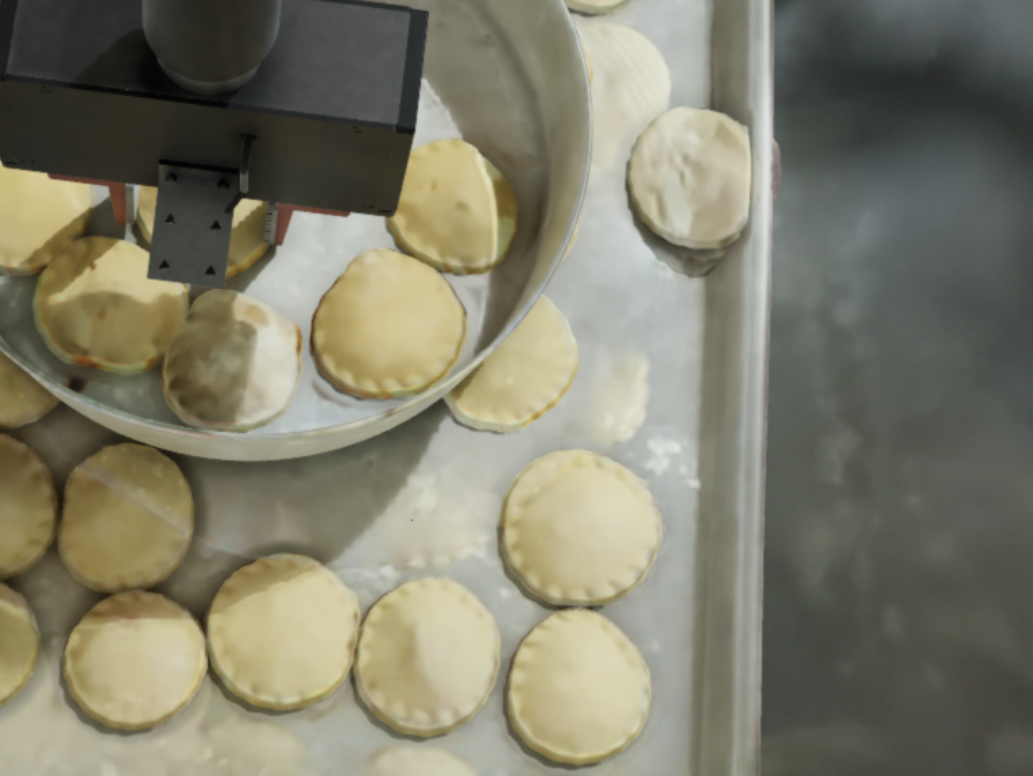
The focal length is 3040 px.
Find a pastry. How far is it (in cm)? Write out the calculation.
Position in the image: (297, 624)
Edge pixels: (267, 708), (293, 553)
Span in the image = √((293 - 267)² + (708 - 553)²) = 157 px
Real span ≈ 5.8 cm
Distance = focal length · real span / span in the image = 3040 · 5.8 / 157 = 112.3 cm
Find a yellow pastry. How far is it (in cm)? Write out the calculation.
Position in the image: (443, 190)
Edge pixels: (435, 268), (478, 152)
Span in the image = √((478 - 435)² + (268 - 152)²) = 124 px
Real span ≈ 4.9 cm
Distance = focal length · real span / span in the image = 3040 · 4.9 / 124 = 120.1 cm
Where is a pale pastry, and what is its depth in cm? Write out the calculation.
Position in the image: (693, 211)
Edge pixels: (689, 106), (689, 248)
Span in the image = 248 - 106 = 142 px
Real span ≈ 5.7 cm
Distance = focal length · real span / span in the image = 3040 · 5.7 / 142 = 122.0 cm
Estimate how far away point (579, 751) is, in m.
1.112
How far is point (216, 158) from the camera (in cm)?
102.9
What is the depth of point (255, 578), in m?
1.126
